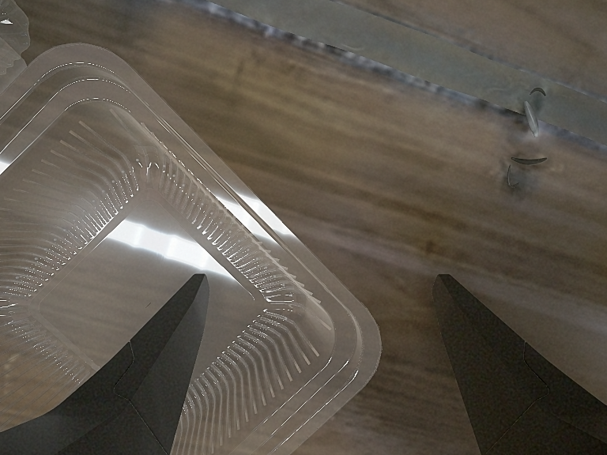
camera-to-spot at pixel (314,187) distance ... 5.5 inches
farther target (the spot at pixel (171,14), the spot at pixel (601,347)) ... The spot at pixel (601,347)
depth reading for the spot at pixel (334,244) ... 5.6 inches
